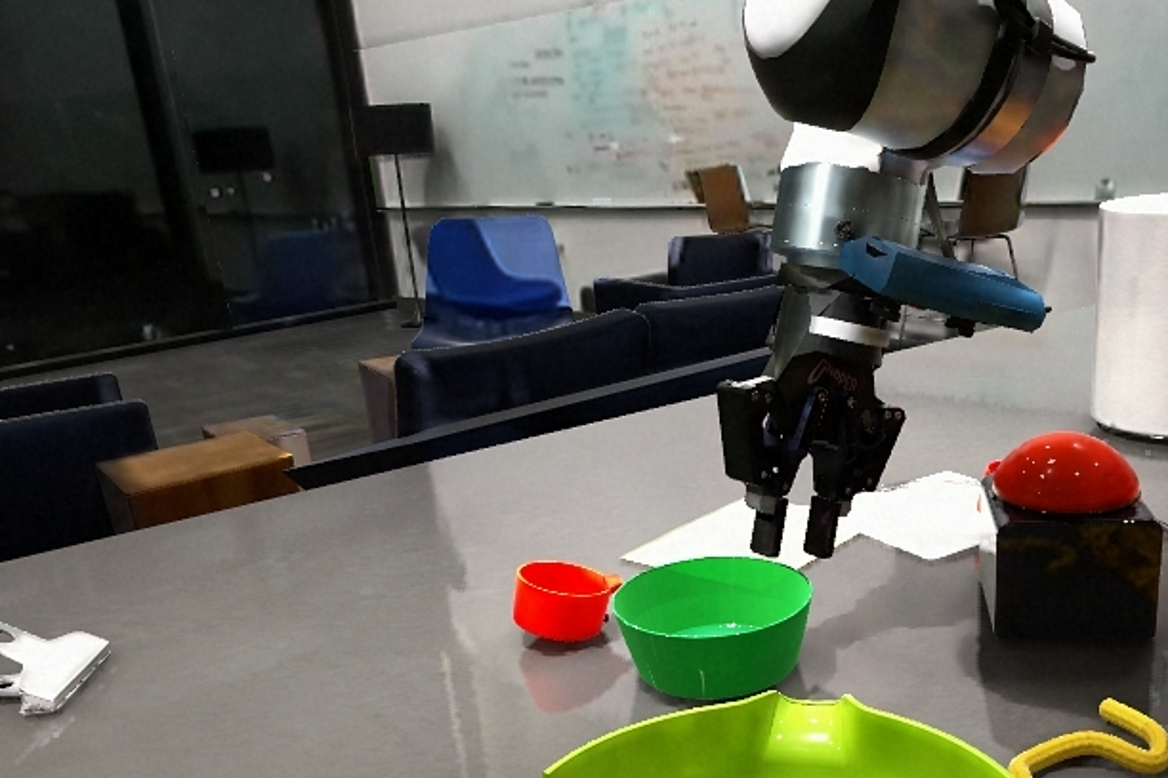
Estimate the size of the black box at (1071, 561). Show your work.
Actual size ~ 12.8 cm
Edges: (1071, 430), (1071, 638)
Apparent size = 638 - 430 = 208 px
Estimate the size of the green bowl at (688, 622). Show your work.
Actual size ~ 10.6 cm
Edges: (620, 628), (804, 628)
Apparent size = 804 - 620 = 184 px
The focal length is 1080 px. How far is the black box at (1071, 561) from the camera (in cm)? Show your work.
Distance = focal length * actual size / apparent size = 1080 * 12.8 / 208 = 66.5 cm
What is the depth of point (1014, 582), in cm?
65.3
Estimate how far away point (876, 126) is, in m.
0.521
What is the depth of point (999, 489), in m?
0.675
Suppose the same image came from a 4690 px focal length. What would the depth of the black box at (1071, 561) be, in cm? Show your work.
Distance = focal length * actual size / apparent size = 4690 * 12.8 / 208 = 288.6 cm
